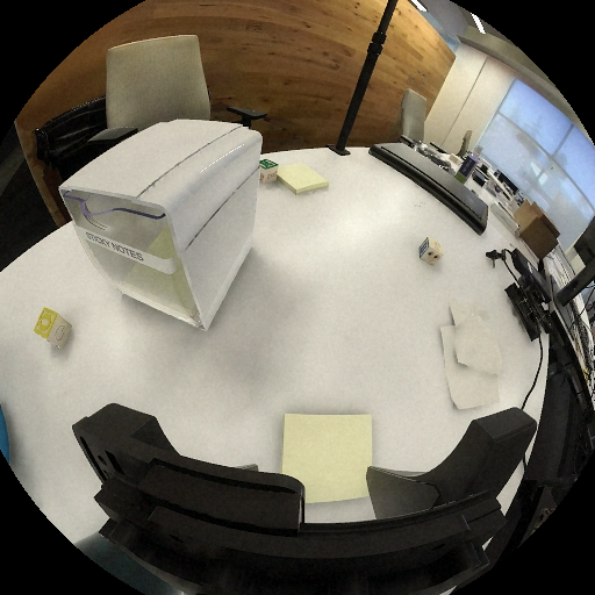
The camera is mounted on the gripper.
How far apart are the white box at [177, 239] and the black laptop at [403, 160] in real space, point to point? 639 millimeters
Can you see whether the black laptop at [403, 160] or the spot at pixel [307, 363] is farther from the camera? the black laptop at [403, 160]
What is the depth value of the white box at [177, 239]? 101 millimeters
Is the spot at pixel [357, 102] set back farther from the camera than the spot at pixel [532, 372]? yes
